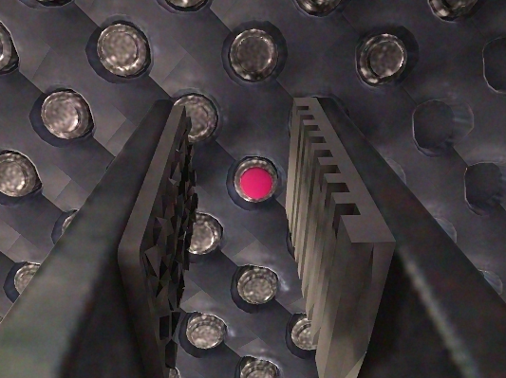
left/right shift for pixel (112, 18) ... left by 2.6 centimeters
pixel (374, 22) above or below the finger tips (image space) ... above
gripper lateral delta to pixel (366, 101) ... right by 2.6 centimeters
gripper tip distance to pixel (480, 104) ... 5.1 centimeters
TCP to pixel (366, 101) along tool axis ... 1.1 centimeters
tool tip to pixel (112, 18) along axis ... 1.7 centimeters
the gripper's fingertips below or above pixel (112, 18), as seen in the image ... below
